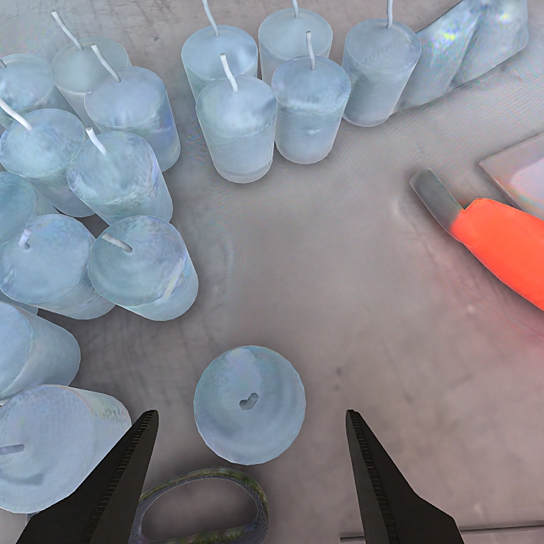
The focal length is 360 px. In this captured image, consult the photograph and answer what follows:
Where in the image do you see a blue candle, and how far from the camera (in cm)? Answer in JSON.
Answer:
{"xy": [232, 400], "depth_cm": 11.5}

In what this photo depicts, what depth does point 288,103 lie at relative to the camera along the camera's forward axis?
16.5 cm

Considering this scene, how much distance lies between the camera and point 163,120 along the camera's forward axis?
0.560 ft

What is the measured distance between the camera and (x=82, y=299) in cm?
14.5

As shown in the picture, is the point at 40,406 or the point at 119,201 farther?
the point at 119,201

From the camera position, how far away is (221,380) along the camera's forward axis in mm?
121

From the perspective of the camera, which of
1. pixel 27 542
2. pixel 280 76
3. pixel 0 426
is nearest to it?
pixel 27 542

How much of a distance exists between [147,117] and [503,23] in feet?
0.74

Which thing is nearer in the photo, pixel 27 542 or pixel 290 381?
pixel 27 542

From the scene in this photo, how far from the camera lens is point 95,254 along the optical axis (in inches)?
5.46

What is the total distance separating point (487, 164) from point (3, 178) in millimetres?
238

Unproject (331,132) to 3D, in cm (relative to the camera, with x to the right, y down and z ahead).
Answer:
(3.0, -7.1, 18.0)

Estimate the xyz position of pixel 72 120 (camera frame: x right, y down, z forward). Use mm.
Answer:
(-90, -69, 161)

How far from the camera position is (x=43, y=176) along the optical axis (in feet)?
0.50

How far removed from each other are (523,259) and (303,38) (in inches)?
5.82

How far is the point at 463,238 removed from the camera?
175 mm

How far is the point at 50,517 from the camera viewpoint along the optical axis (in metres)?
0.07

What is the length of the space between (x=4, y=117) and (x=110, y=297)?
0.11 meters
